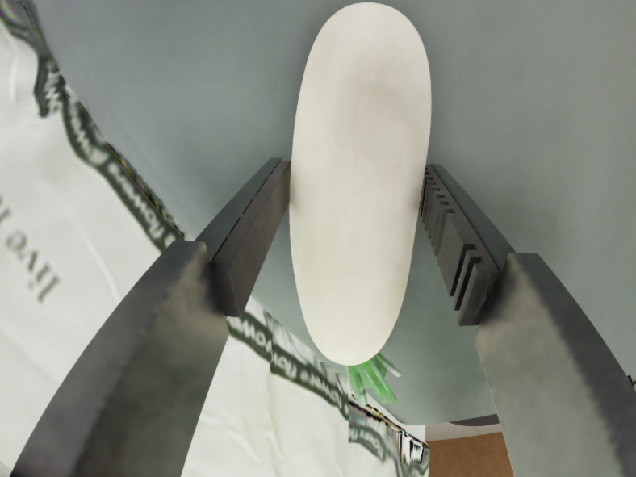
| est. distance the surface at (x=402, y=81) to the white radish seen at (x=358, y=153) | 19 millimeters. |
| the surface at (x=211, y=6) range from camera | 96 millimeters. |
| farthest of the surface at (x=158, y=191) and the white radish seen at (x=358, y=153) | The surface at (x=158, y=191). |
